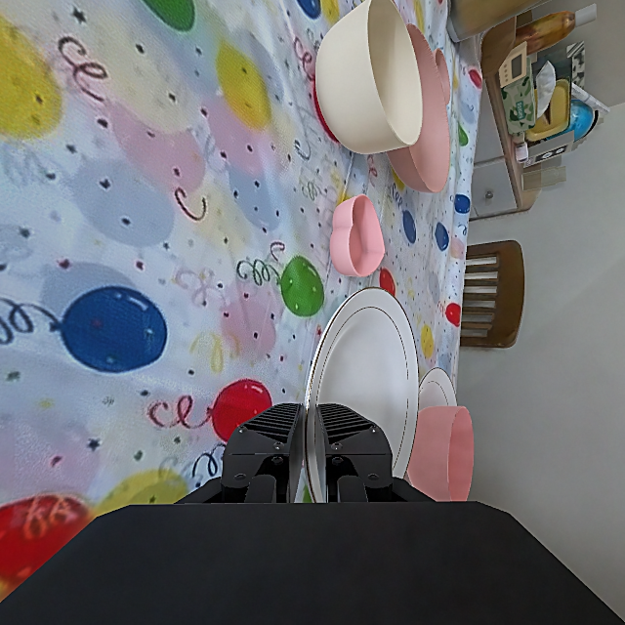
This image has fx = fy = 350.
<question>Teleop check — nudging the hand 7.2 centimetres forward, would it still be short of the pink heart dish @ (354,214)?</question>
<answer>Yes</answer>
<question>How far do the fingertips need to slide left or right to match up with the pink heart dish @ (354,214), in cm? Positive means right.</question>
<answer>3.9</answer>
<question>fingertips—the cream bowl @ (371,83) distance, in cm?</question>
<answer>22.9</answer>
